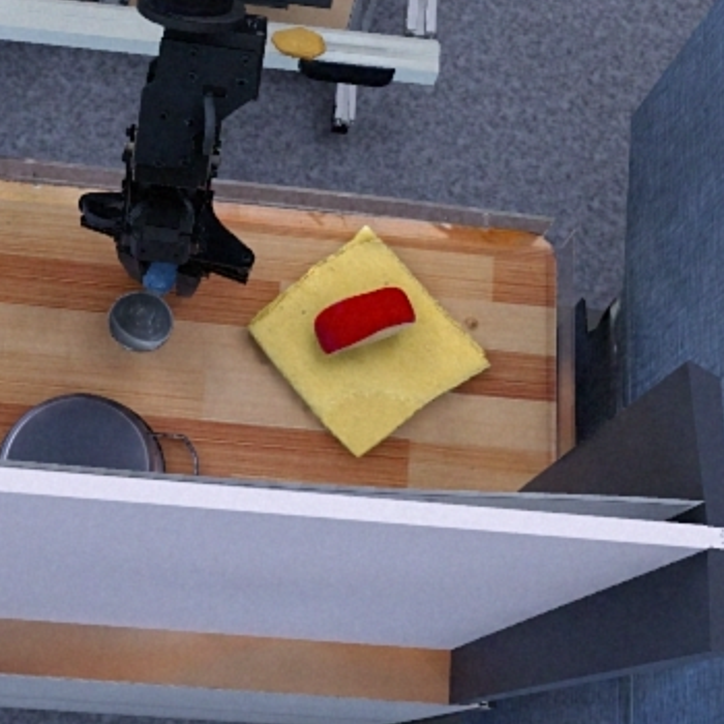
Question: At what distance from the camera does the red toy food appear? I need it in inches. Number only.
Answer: 32.4

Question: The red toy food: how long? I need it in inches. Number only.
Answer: 2.4

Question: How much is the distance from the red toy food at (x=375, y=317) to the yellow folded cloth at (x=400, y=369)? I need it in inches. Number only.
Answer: 1.7

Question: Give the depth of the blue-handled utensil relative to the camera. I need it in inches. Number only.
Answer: 32.2

